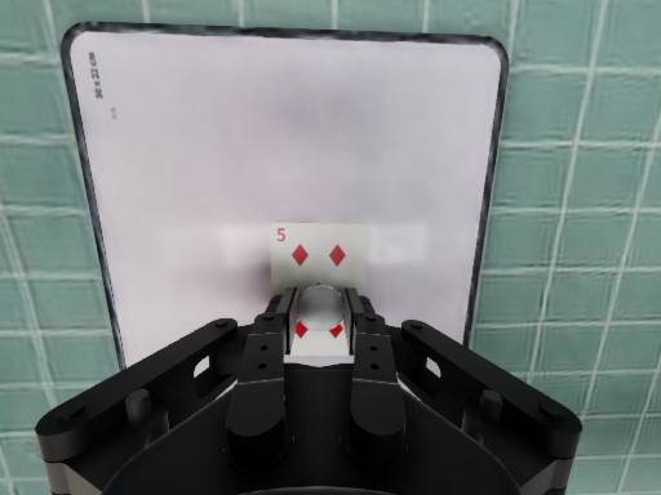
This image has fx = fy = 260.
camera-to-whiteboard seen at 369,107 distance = 13.9cm
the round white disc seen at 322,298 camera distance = 14.8cm
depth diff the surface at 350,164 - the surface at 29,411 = -3.1cm
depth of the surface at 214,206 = 14.7cm
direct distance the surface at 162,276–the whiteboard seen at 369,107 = 15.3cm
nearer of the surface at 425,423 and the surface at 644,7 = the surface at 425,423
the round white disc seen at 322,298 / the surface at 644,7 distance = 23.3cm
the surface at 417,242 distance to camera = 15.6cm
